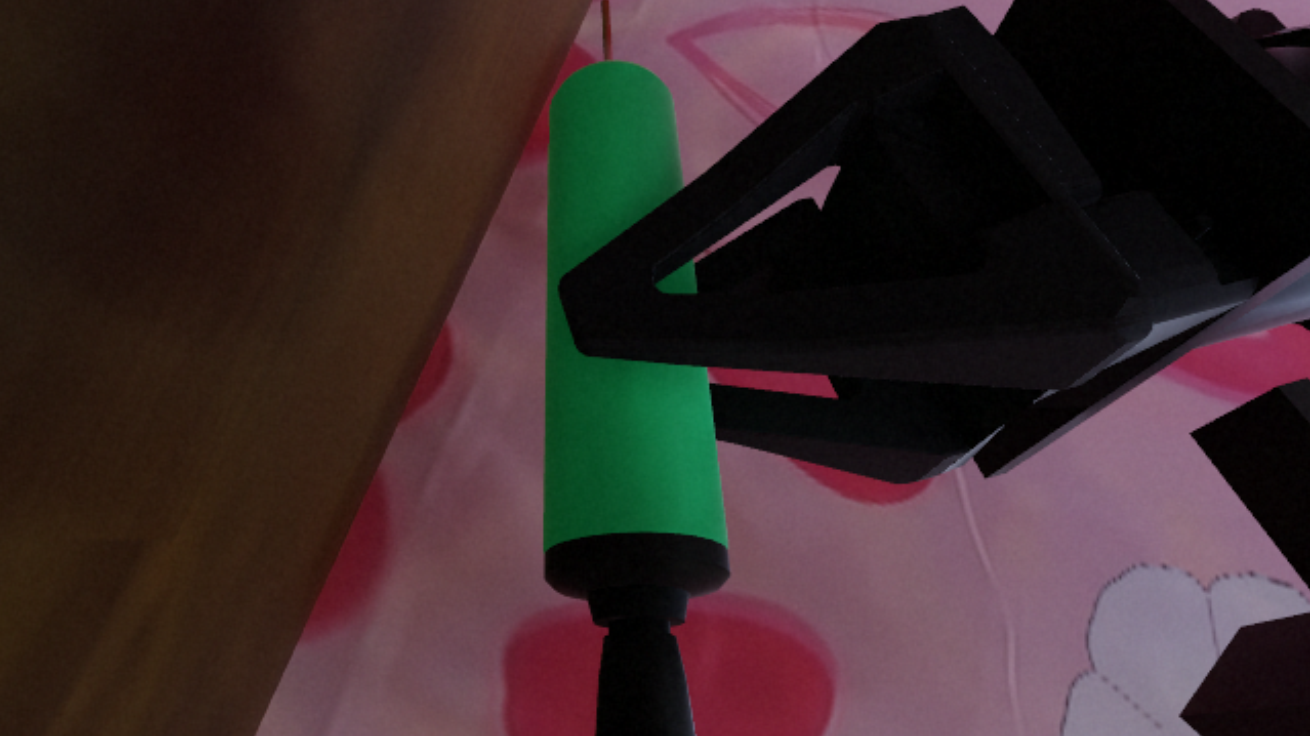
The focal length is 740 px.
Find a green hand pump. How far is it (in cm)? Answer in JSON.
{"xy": [644, 560], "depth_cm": 10.5}
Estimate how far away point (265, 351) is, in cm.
24.4
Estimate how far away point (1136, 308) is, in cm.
9.9
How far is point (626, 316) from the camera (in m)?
0.12
